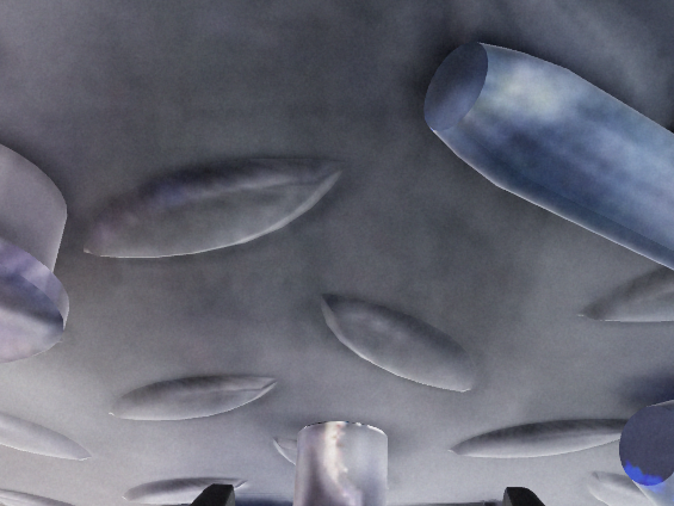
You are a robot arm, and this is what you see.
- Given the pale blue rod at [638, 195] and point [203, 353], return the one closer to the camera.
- the pale blue rod at [638, 195]
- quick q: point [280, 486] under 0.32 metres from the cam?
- yes
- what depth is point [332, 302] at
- approximately 0.088 metres
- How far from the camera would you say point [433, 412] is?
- approximately 0.115 metres
